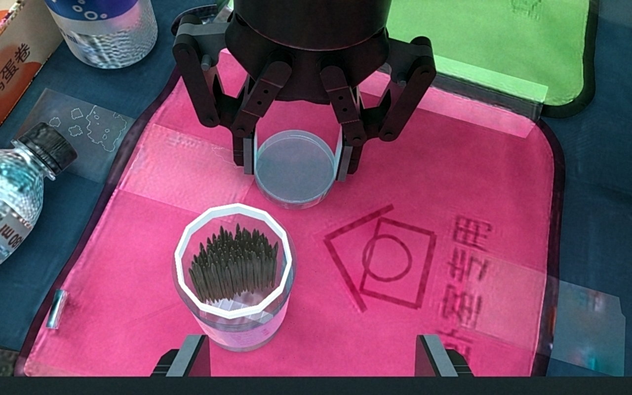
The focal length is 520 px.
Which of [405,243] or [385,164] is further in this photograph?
[385,164]

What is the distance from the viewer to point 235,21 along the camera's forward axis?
0.25 meters

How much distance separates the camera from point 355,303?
0.33m

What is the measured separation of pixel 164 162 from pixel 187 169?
1.7 cm

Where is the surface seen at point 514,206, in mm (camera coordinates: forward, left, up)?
(366, -138, -6)

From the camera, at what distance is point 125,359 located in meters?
0.30

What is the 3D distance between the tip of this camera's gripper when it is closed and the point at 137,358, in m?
0.16

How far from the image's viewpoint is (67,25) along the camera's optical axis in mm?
339

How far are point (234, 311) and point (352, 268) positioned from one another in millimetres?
139

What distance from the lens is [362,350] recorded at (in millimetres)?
317

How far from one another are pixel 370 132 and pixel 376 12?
0.10m

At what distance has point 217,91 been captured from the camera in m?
0.31

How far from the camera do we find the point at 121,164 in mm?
351

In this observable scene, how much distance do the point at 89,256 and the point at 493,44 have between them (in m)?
0.34

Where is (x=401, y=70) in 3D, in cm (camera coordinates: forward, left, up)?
(28.0, -4.6, 6.8)

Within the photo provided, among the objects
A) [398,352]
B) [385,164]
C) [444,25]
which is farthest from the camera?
[444,25]

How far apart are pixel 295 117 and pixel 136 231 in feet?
0.44

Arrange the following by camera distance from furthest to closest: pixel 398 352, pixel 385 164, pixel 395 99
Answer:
pixel 385 164 → pixel 398 352 → pixel 395 99

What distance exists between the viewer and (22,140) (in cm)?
30.5

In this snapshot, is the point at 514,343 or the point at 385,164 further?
the point at 385,164

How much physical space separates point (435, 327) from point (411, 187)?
9.6 cm

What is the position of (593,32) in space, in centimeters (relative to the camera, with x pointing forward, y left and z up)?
(43.8, -23.2, 13.8)

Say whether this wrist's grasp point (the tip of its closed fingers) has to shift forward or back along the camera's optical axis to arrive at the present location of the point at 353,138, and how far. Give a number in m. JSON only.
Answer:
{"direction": "forward", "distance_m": 0.123}

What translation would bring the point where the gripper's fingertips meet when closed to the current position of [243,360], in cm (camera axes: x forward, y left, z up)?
(12.0, 4.1, -3.9)

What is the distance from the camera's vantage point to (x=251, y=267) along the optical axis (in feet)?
0.86

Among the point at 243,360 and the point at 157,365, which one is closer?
the point at 157,365

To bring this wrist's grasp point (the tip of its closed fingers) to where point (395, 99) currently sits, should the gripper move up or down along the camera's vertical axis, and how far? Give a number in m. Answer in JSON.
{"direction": "up", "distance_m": 0.111}
